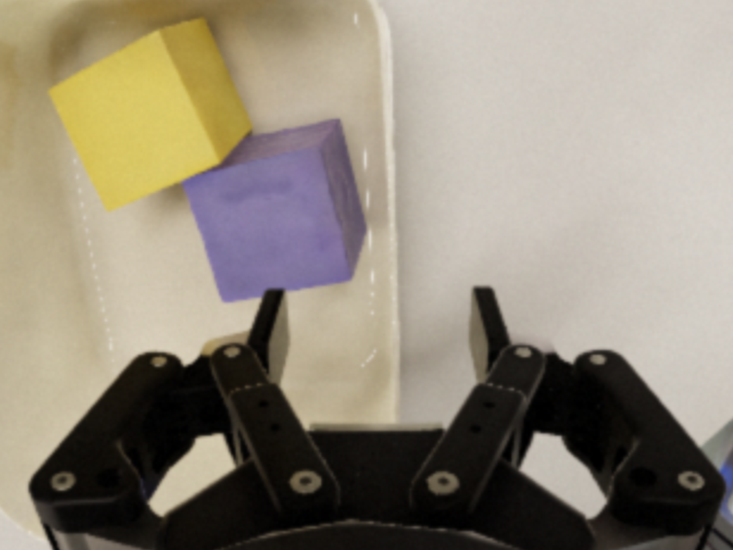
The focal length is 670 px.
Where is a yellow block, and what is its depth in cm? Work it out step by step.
Pixel: (165, 134)
Edge pixels: (122, 47), (183, 178)
Apparent size = √((183 − 122)² + (178 − 47)²) = 145 px
Actual size ≈ 6.0 cm
Distance = focal length × actual size ÷ apparent size = 670 × 6.0 ÷ 145 = 27.7 cm
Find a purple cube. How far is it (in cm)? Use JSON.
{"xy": [298, 222], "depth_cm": 27.4}
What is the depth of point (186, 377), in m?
0.16
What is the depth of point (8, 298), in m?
0.28
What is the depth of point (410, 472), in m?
0.13
